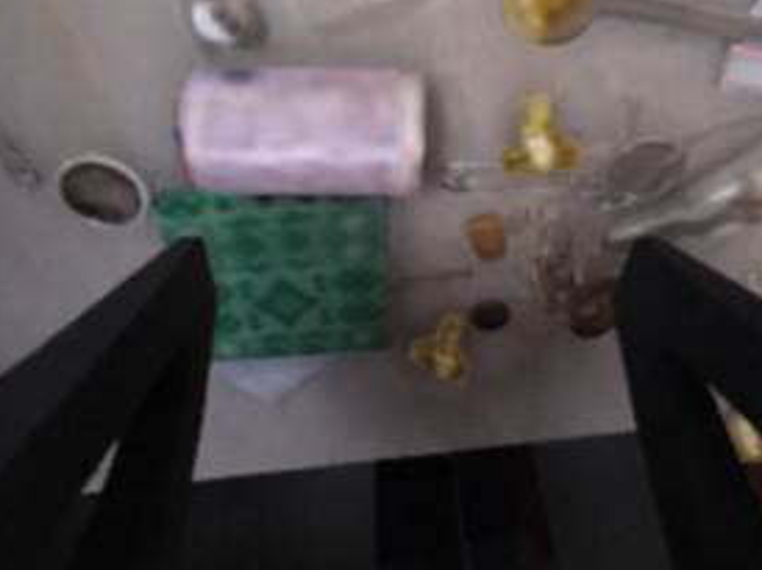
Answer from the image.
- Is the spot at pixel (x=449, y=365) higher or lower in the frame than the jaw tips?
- lower
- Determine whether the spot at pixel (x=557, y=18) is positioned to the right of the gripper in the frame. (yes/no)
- yes
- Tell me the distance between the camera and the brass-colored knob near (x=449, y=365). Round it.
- 0.17 m
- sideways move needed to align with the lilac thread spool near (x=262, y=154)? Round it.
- 0.03 m to the left
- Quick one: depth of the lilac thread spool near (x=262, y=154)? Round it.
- 0.11 m
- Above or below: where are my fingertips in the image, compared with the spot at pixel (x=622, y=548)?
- above
